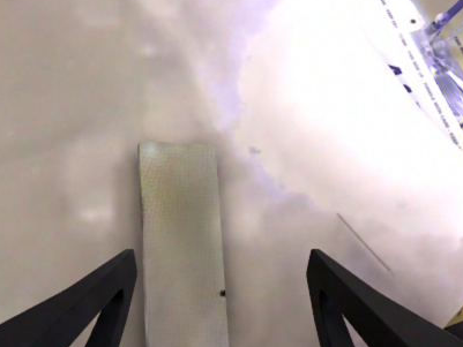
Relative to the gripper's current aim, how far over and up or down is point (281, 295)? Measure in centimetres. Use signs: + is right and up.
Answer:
[3.8, -6.9]
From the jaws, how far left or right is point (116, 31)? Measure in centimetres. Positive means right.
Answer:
-9.1
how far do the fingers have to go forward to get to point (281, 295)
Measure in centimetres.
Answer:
4.2
